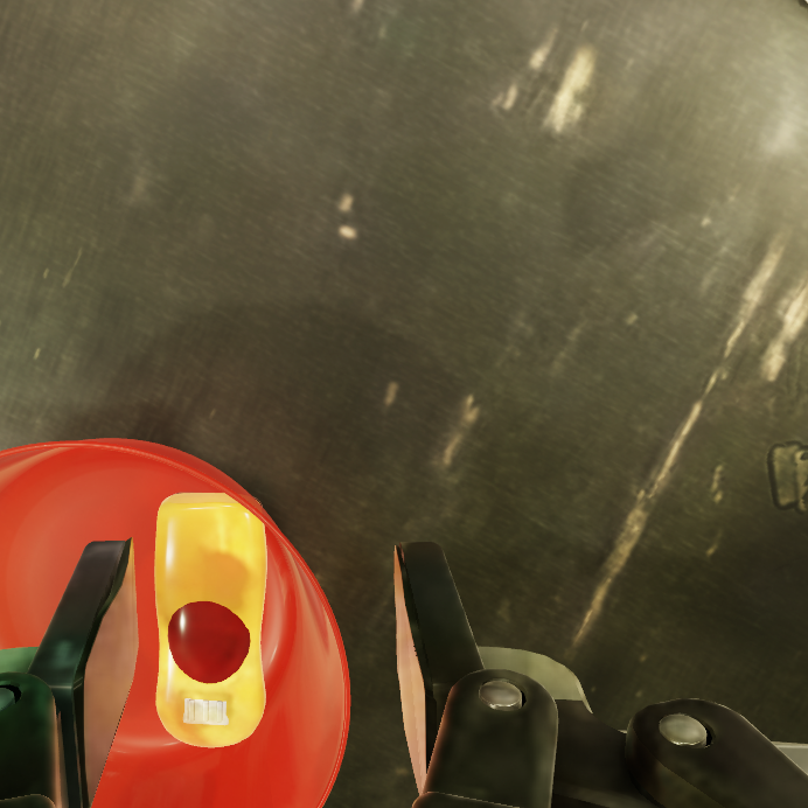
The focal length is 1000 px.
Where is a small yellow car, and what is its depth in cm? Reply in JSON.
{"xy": [223, 611], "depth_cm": 25.9}
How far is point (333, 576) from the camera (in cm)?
27.4
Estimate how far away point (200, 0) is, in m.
0.249
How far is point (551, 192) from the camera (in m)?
0.252
